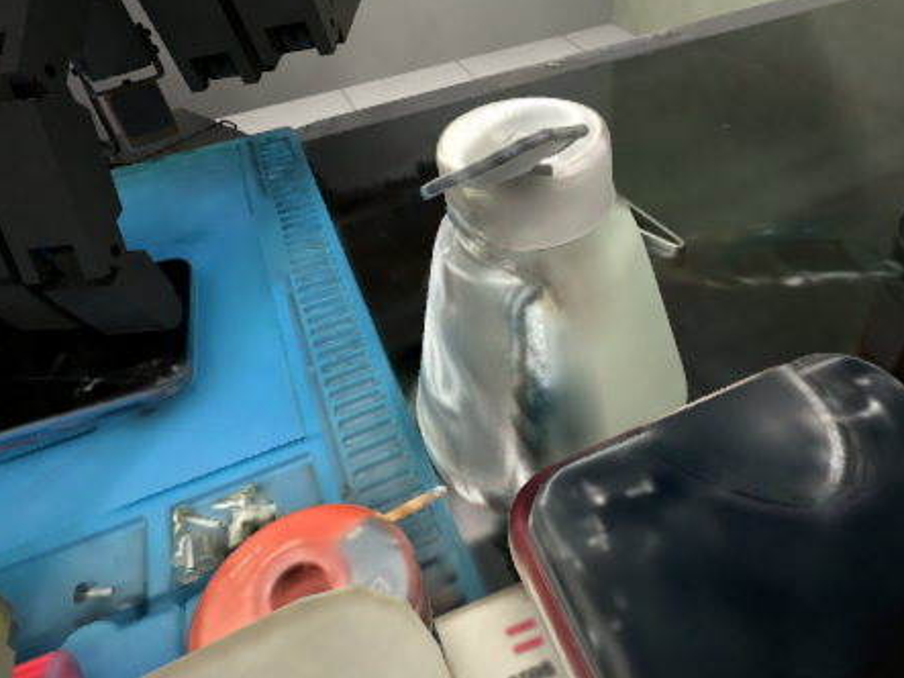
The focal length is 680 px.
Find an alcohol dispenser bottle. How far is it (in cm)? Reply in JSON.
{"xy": [566, 246], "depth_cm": 14.8}
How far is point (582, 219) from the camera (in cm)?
14.5
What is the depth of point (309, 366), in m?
0.221
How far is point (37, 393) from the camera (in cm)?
21.2
